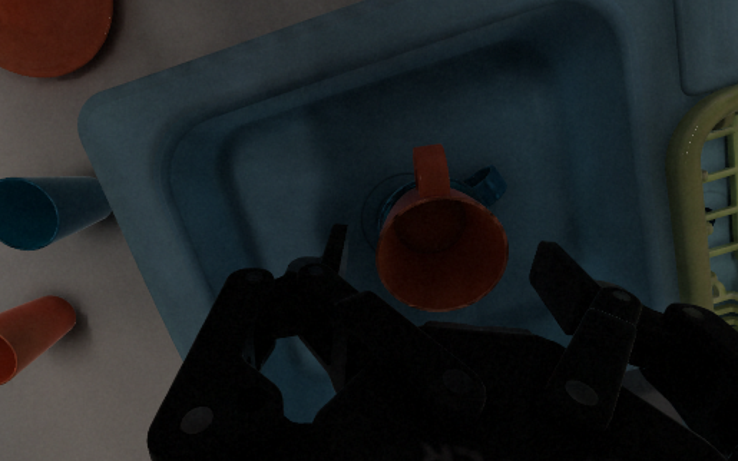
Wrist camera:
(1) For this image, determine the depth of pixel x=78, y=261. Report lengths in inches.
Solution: I'd say 9.9 in.
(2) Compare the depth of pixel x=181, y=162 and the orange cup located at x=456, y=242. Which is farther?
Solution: The orange cup located at x=456, y=242 is the more distant one.
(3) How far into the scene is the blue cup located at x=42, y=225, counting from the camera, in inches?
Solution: I'd estimate 8.5 in.
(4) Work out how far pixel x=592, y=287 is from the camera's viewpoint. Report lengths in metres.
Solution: The depth is 0.121 m.
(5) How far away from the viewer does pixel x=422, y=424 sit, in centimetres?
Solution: Close to 7.0 cm.
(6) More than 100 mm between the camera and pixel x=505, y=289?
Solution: Yes.
